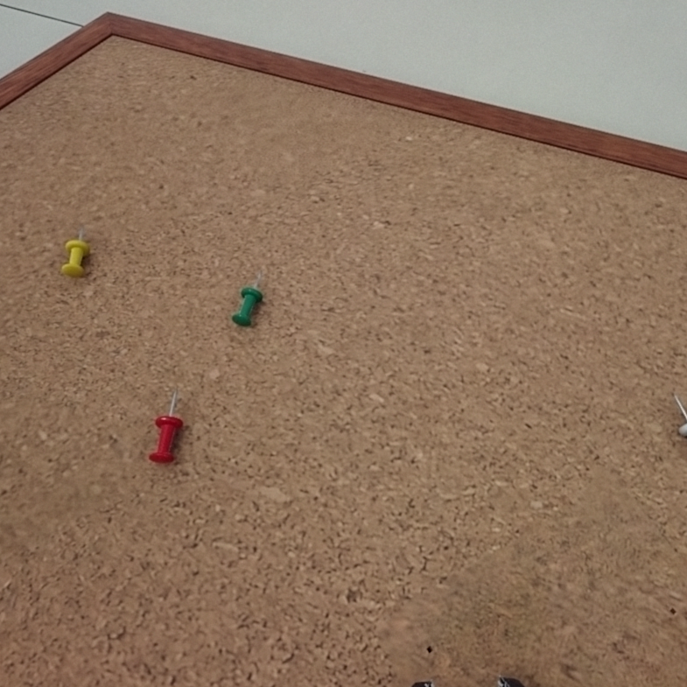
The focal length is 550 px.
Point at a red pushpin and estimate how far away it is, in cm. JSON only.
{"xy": [168, 423], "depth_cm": 16.3}
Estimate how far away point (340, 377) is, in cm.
18.1
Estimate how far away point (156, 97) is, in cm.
27.4
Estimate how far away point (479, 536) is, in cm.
15.1
